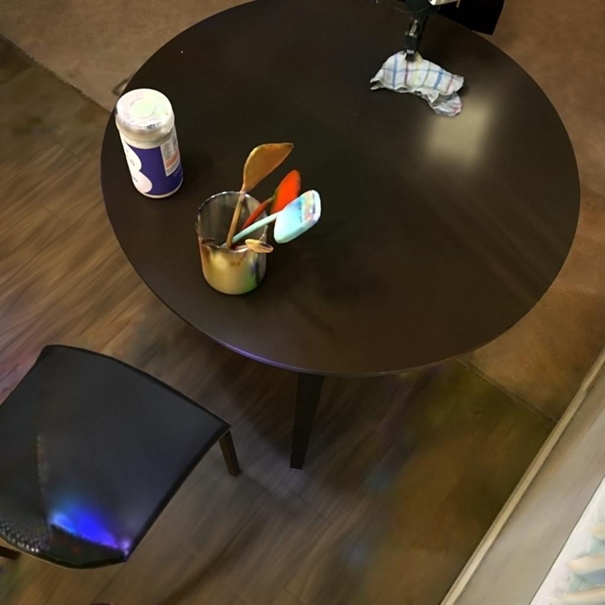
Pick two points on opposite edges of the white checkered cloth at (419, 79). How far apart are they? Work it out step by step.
Real size ≈ 19.2 cm
Edge pixels: (382, 65), (457, 94)
Size in pixels = √((457 − 382)² + (94 − 65)²) = 80 px
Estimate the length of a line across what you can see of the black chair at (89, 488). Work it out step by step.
Real size ≈ 43.2 cm
Edge pixels: (47, 562), (155, 376)
Size in pixels = √((155 − 47)² + (562 − 376)²) = 215 px
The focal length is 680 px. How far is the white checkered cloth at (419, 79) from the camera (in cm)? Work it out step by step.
Depth = focal length × real size ÷ size in pixels = 680 × 19.2 ÷ 80 = 163.2 cm
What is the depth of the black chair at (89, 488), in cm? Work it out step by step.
Depth = focal length × real size ÷ size in pixels = 680 × 43.2 ÷ 215 = 136.6 cm
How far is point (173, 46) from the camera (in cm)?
164.7
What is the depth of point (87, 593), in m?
1.761
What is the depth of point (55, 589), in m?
1.761
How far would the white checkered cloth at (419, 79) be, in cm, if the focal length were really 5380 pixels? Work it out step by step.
Depth = focal length × real size ÷ size in pixels = 5380 × 19.2 ÷ 80 = 1291.2 cm
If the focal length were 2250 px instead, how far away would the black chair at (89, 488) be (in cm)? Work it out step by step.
Depth = focal length × real size ÷ size in pixels = 2250 × 43.2 ÷ 215 = 452.1 cm
